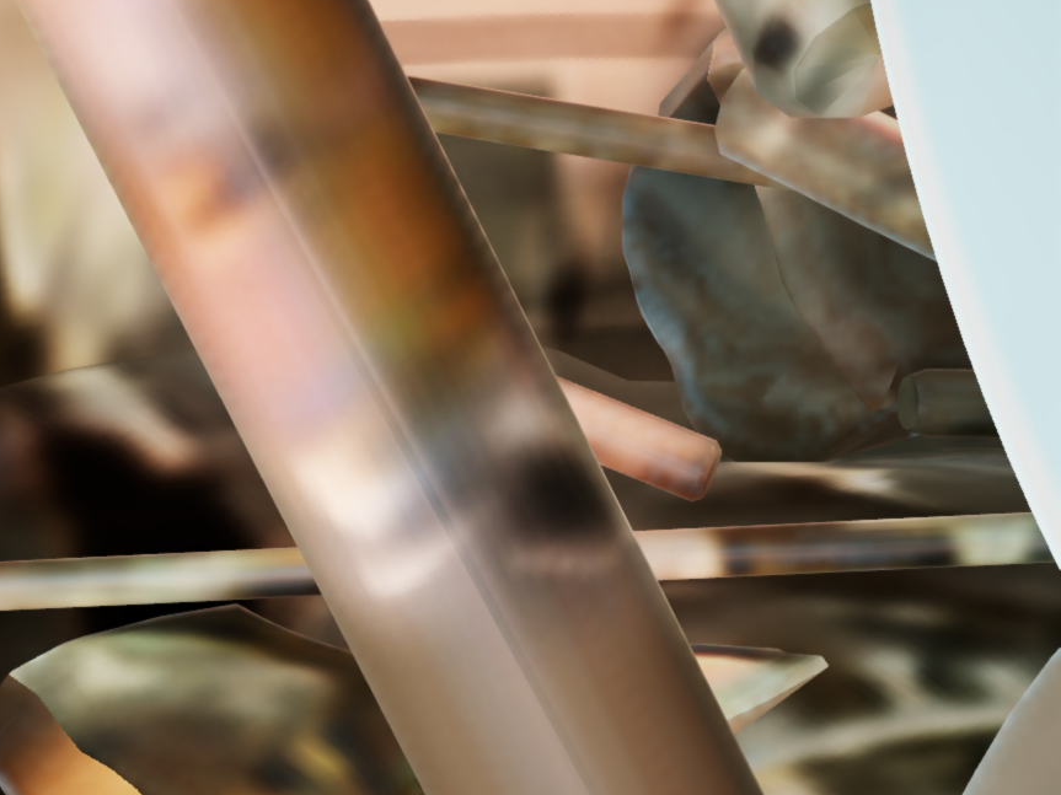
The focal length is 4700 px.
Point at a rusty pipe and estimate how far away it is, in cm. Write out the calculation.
Location: (446, 442)
Opposite edges: (277, 509), (551, 368)
Size in pixels = sqrt((551 - 277)**2 + (509 - 368)**2) = 308 px
True size ~ 3.6 cm
Distance = focal length * true size / size in pixels = 4700 * 3.6 / 308 = 54.9 cm
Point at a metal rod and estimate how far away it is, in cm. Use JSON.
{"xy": [293, 570], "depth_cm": 68.5}
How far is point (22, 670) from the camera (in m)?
0.698
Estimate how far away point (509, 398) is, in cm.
54.2
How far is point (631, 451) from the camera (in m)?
0.697
